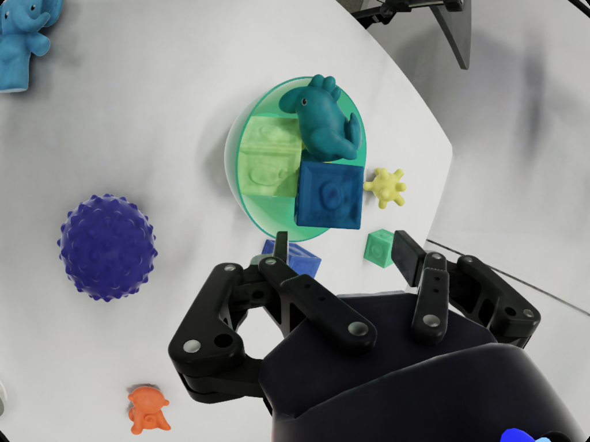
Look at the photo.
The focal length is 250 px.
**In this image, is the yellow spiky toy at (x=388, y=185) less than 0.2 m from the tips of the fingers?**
No

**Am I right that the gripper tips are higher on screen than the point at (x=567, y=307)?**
Yes.

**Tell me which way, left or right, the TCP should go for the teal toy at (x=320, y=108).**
In this image, the teal toy at (x=320, y=108) sits on the gripper's left.

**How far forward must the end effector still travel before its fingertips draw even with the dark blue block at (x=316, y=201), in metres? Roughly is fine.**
Moving straight along its axis, the tool tip reaches the level of the dark blue block at (x=316, y=201) after 0.04 m.

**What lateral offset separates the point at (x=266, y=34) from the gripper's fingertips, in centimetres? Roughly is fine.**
The lateral move that lines the hand up with the point at (x=266, y=34) is 6 cm left.

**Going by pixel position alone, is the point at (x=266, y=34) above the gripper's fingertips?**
Yes.

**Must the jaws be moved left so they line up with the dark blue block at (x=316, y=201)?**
Yes

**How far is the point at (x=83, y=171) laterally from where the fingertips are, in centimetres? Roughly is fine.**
The side-to-side move that centers the gripper on the point at (x=83, y=171) is 21 cm left.

